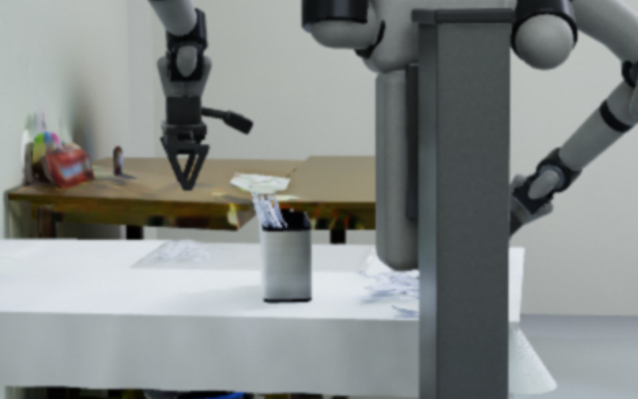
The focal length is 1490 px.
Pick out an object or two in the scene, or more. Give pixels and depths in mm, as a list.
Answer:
- clear plastic bag (174, 252): 2918 mm

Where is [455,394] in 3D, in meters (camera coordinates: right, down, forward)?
(0.184, 0.264, 2.019)

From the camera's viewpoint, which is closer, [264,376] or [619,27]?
[619,27]

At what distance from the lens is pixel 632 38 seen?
2.284m

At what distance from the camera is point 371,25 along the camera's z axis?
2086 millimetres

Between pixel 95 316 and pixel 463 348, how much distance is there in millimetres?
720

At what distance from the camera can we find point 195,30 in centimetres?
225.9

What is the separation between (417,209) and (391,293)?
47.2 cm

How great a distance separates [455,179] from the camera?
197.9 centimetres

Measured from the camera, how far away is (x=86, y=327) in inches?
97.15

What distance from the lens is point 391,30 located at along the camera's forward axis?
2.083 metres

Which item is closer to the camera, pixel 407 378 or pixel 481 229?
pixel 481 229

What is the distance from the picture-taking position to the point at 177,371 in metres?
2.462

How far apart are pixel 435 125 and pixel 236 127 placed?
1.599ft

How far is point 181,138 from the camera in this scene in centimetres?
242.4

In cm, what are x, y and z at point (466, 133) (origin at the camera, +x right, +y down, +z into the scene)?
(19.5, -8.7, 197.4)

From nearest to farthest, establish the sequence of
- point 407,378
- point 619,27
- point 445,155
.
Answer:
1. point 445,155
2. point 619,27
3. point 407,378

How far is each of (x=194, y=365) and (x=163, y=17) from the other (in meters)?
0.605
